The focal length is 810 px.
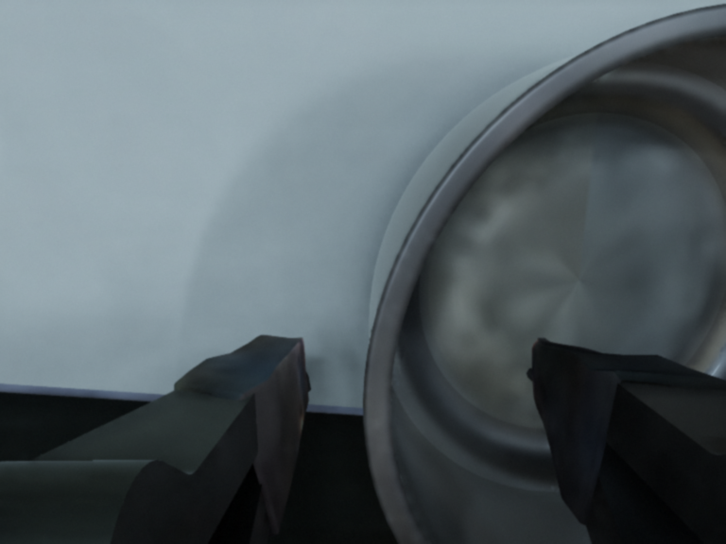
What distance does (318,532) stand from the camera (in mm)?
204

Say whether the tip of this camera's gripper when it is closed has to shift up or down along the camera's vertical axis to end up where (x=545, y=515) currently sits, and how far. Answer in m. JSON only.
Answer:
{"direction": "down", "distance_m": 0.039}

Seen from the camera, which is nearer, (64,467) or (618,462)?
(64,467)

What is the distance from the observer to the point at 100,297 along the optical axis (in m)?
0.17

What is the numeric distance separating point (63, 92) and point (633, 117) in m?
0.12

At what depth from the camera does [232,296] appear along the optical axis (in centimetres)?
17.2

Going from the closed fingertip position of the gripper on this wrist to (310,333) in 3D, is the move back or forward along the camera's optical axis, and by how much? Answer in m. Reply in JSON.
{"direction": "forward", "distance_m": 0.041}

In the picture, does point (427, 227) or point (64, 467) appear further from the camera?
point (427, 227)

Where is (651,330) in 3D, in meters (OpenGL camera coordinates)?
(0.069, -0.014, -0.193)

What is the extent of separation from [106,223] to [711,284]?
138 mm

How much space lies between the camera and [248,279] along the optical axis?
172 millimetres

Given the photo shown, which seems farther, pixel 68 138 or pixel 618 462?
pixel 68 138

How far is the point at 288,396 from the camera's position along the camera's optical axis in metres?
0.12

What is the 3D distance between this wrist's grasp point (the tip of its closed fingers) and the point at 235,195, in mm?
55

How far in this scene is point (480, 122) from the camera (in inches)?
5.33

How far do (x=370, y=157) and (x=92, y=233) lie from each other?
5.9 centimetres

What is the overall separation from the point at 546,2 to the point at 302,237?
70 millimetres

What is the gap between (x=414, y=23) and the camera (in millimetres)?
162

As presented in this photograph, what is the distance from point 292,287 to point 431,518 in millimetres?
56

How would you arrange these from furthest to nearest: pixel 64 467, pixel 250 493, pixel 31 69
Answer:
pixel 31 69 > pixel 250 493 > pixel 64 467

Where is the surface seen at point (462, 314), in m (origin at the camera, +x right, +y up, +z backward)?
(0.022, -0.010, -0.182)

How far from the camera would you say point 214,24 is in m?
0.15

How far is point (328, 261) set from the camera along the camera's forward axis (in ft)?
0.57

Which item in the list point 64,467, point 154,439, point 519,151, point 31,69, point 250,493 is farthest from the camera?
point 519,151

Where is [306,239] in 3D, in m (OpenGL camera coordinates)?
(-0.012, 0.007, -0.171)

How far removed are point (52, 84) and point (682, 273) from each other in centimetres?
14.3

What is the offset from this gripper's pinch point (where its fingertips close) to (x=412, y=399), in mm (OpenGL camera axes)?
(2, -12, -43)
